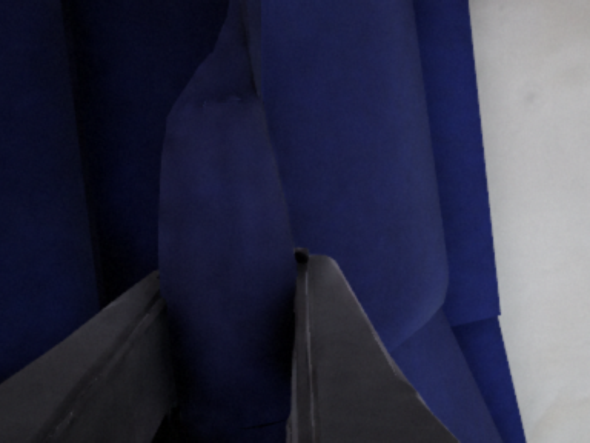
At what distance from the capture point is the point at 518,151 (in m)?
0.186

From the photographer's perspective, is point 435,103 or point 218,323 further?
point 435,103

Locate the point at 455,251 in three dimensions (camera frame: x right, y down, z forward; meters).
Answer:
(0.030, 0.006, 0.173)

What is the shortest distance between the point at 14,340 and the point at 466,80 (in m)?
0.091

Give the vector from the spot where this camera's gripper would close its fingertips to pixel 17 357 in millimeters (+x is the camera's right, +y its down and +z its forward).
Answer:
(-34, 10, 36)

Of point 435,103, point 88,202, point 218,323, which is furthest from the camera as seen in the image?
point 435,103

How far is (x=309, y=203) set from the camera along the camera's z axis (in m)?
0.122

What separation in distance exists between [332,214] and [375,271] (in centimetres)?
1.4

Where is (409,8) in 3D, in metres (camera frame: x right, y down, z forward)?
(0.020, -0.037, 0.162)

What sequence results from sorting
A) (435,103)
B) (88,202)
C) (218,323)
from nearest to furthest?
(218,323) → (88,202) → (435,103)

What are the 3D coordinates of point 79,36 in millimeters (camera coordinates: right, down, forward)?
(-33, -29, 146)

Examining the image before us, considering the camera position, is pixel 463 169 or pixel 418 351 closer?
pixel 418 351

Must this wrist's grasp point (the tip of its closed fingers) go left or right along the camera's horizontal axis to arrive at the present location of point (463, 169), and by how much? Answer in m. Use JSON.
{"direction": "right", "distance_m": 0.037}

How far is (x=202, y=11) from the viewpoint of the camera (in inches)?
6.02

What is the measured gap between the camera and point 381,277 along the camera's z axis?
0.447 ft

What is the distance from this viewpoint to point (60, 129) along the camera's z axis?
0.449 feet

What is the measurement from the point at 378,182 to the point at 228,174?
0.177 feet

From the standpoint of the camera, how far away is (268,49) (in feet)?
0.378

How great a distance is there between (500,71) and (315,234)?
0.254 ft

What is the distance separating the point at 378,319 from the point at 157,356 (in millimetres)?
57

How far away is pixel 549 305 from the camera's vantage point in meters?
0.194

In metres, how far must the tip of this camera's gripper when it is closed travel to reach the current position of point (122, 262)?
0.054

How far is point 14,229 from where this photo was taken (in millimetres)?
136

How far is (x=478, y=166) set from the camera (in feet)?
0.575

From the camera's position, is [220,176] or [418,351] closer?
[220,176]

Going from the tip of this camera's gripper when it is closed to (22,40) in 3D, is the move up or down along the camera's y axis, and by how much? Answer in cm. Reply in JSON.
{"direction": "up", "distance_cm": 3.6}
